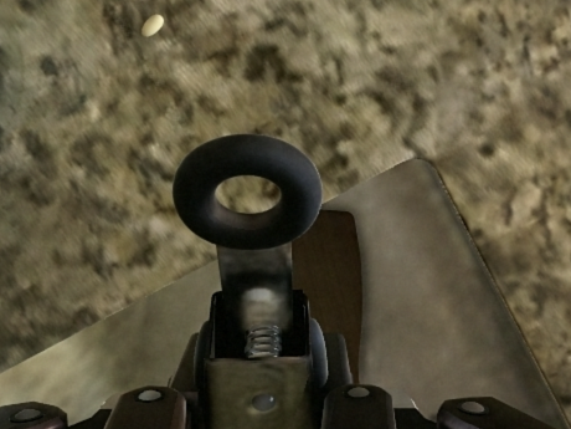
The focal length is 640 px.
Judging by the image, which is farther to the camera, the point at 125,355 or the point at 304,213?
the point at 125,355

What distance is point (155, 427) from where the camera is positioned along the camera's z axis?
102 mm

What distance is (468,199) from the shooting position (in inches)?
9.61

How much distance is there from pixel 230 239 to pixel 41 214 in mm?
169

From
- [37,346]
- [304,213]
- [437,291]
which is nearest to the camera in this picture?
[304,213]

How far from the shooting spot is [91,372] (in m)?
0.468

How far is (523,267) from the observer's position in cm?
25.2

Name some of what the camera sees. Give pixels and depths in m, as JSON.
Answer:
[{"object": "utensil", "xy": [242, 410], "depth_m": 0.124}]

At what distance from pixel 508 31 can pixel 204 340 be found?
167 millimetres

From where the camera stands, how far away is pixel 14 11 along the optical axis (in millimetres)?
228

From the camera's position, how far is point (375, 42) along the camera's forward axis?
0.745 feet

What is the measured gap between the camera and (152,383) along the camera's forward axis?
47.0 centimetres

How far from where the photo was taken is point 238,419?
126 millimetres

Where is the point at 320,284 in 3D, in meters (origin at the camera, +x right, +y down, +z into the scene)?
(0.024, 0.046, 0.431)

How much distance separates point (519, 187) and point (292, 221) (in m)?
0.164

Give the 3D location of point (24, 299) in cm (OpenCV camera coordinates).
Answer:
(-10.5, 3.3, 26.4)

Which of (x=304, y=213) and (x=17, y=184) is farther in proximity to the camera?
(x=17, y=184)

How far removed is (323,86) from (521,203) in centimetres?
8.9
